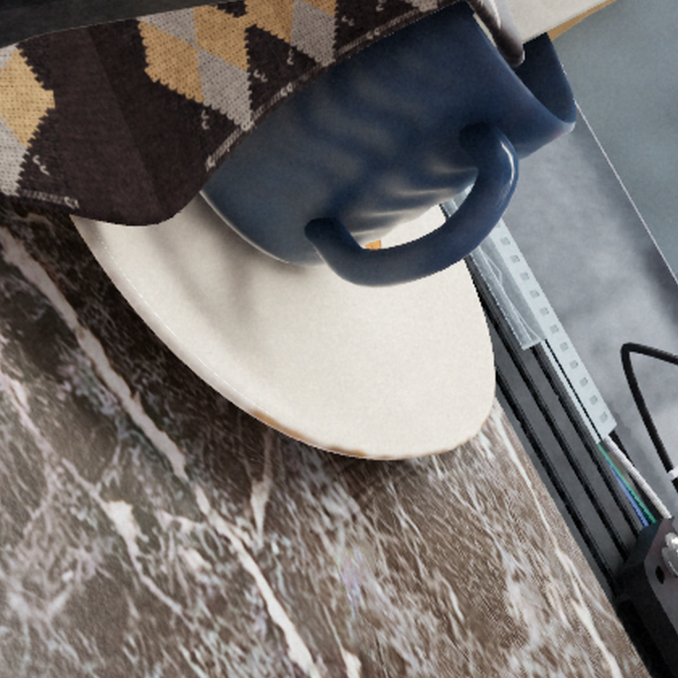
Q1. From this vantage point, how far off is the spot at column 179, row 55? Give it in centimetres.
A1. 21.5

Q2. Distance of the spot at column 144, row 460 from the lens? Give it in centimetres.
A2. 21.7

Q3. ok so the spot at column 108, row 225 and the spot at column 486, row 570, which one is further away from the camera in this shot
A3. spot at column 486, row 570

